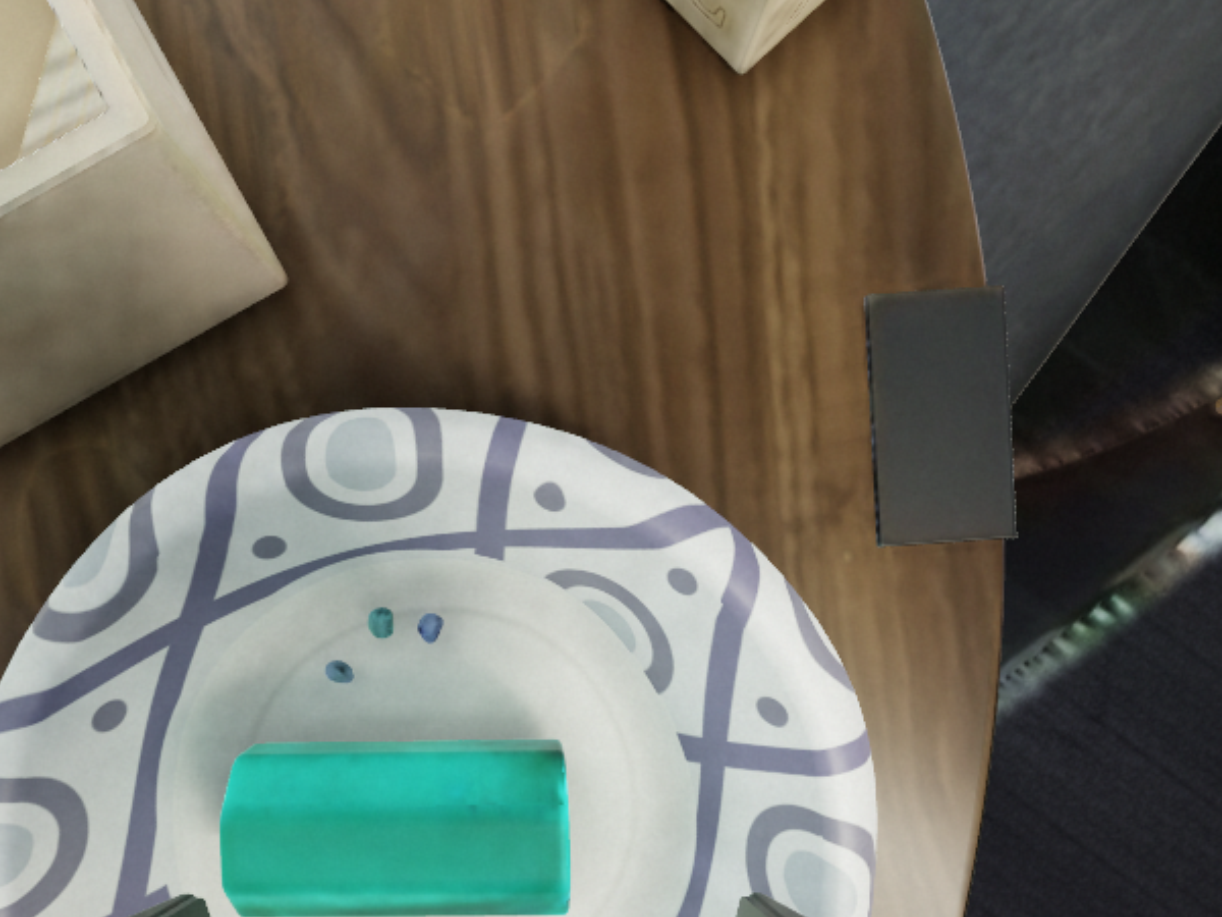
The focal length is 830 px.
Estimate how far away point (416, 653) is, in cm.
16.8
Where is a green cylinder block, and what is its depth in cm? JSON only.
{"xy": [451, 832], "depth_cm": 13.9}
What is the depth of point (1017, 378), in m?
0.848
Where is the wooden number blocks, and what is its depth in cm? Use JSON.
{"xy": [732, 9], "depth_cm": 15.3}
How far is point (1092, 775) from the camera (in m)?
1.205
